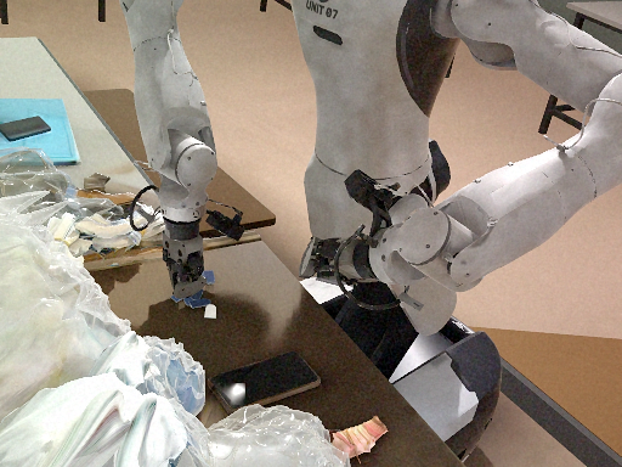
36 cm — is the translucent white bag located at 26,438 closer than that to the camera?
1: Yes 2: No
2
Which object, the black phone located at 259,388 or the dark rectangular slab located at 26,130, has more distance to the camera?
1: the black phone 2: the dark rectangular slab
2
Determine the additional camera distance of pixel 335,300 over pixel 478,12.
1: 49.3 cm 2: 89.3 cm
2
